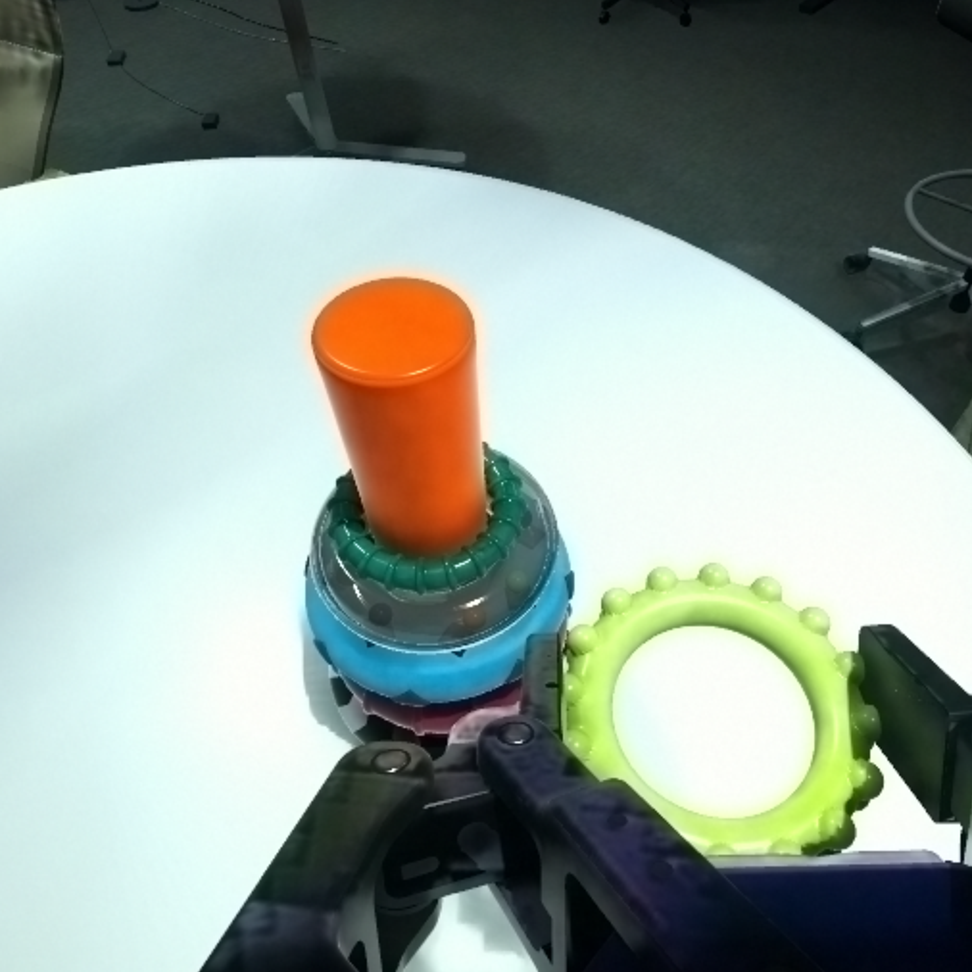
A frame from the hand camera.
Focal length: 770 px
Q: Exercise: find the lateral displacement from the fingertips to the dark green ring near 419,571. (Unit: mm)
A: 72 mm to the left.
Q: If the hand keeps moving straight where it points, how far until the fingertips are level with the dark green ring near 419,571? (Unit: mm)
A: 61 mm.
